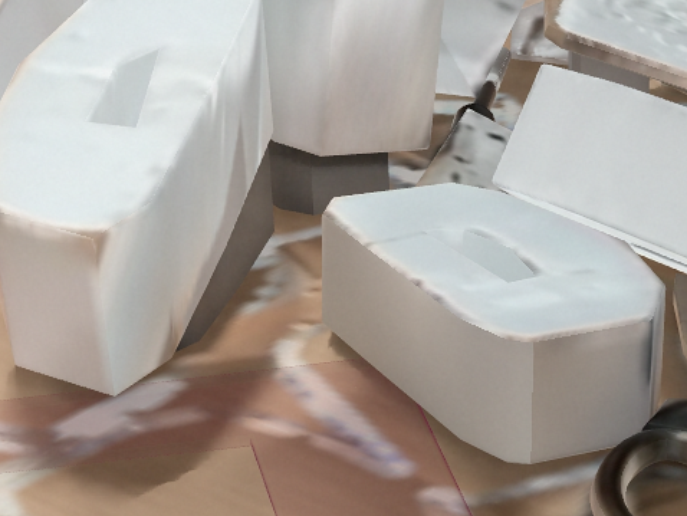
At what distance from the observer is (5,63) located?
0.519 meters

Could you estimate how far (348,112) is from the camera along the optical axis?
0.483 meters

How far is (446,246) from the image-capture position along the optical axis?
0.424 m

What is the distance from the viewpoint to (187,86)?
0.436 metres

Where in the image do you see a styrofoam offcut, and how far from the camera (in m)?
(633, 23), 0.522 m

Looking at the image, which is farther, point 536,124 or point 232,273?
point 232,273

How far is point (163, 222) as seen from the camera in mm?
415

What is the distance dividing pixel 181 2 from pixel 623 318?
0.111 meters

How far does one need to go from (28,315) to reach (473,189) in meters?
0.084

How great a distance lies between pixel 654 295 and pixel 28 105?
11.2cm

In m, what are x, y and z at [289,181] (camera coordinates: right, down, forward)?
(-0.011, -0.015, 0.499)

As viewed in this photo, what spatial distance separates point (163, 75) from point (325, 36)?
46mm

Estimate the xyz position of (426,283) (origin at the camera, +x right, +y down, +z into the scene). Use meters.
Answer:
(0.013, 0.004, 0.409)

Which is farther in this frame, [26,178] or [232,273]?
[232,273]

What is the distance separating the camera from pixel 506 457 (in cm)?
39.8

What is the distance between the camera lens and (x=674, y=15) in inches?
21.11

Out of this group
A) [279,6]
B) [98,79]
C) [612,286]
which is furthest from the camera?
[279,6]

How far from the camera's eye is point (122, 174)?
1.364ft
